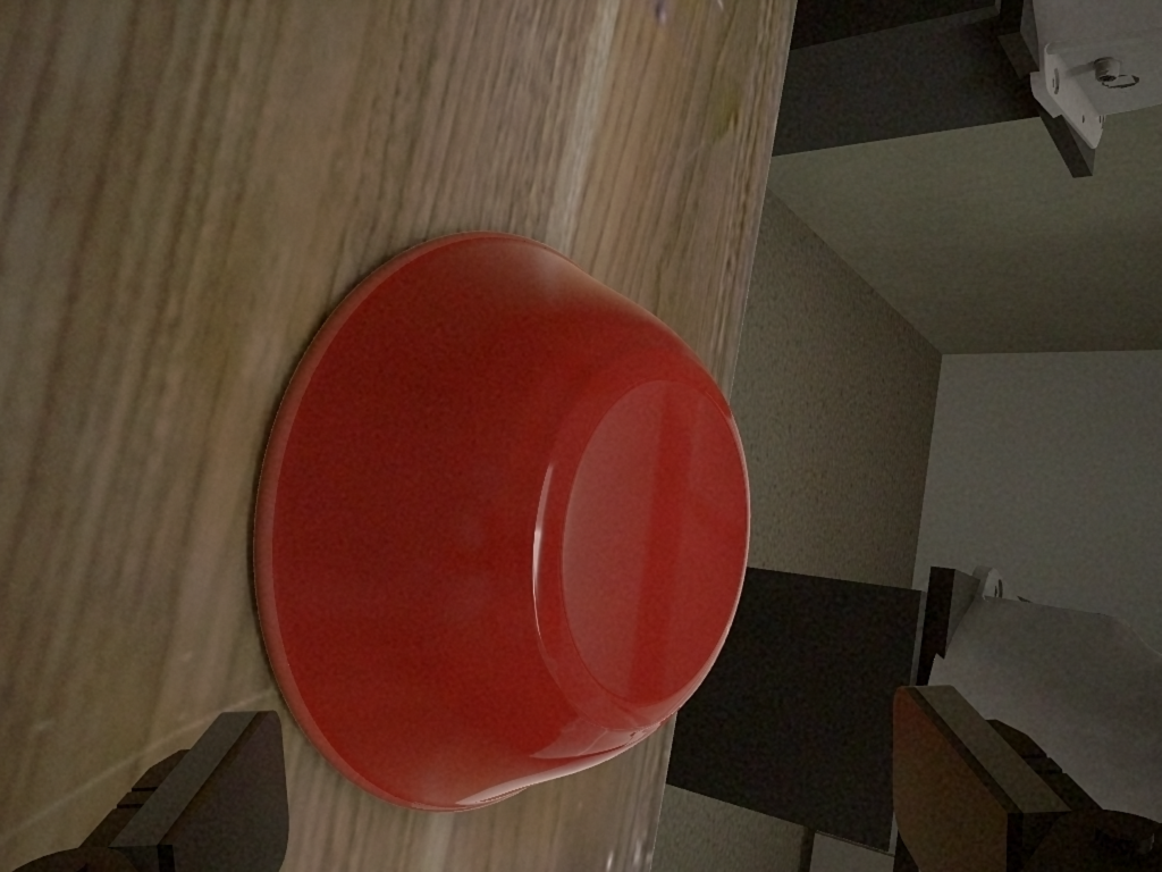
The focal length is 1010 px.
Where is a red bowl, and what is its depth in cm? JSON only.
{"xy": [448, 484], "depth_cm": 21.9}
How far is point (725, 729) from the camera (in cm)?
61.4
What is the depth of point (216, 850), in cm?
11.5
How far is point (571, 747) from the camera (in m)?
0.24
